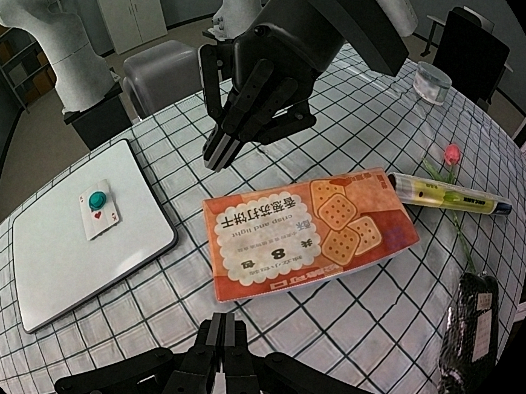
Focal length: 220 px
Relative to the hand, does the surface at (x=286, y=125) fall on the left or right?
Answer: right
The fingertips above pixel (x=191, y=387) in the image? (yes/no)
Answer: yes
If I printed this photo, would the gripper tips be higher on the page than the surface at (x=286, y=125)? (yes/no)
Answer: no
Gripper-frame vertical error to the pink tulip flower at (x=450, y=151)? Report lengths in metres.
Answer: up: 0.146 m
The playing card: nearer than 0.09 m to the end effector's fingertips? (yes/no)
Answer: no
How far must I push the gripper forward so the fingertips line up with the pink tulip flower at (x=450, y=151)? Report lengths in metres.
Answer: 0.126 m
